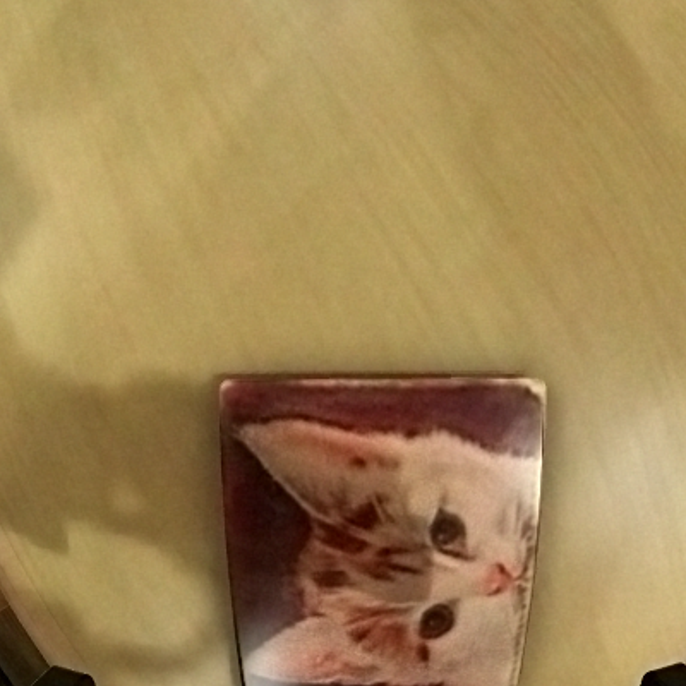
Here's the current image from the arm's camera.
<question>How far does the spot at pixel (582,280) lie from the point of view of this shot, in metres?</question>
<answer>I'd estimate 0.110 metres.</answer>
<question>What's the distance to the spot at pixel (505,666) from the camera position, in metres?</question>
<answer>0.098 metres from the camera.</answer>
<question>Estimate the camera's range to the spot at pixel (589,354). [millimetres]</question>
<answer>Approximately 109 millimetres.</answer>
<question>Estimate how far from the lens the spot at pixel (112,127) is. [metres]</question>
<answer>Estimated at 0.117 metres.</answer>
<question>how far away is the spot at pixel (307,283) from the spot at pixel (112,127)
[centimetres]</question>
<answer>Roughly 7.8 centimetres in a straight line.</answer>
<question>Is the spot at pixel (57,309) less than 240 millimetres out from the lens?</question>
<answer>Yes</answer>
